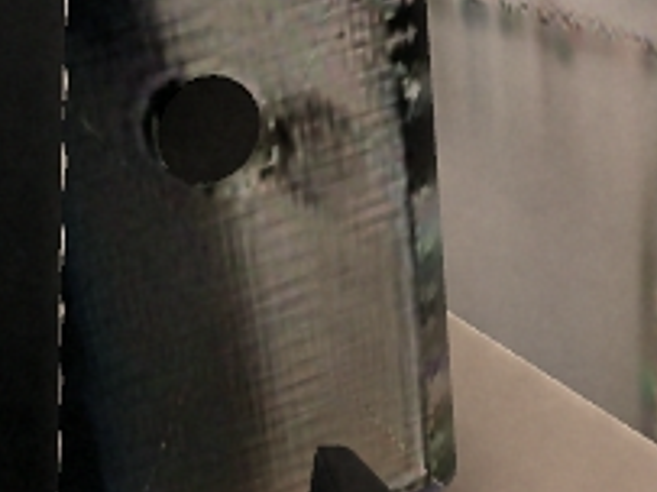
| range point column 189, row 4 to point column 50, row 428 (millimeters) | 116 |
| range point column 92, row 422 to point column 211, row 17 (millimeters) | 72 |
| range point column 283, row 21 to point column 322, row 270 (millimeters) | 46 |
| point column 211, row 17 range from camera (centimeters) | 18.3 |
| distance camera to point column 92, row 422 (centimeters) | 20.0 |
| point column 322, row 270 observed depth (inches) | 8.3 |
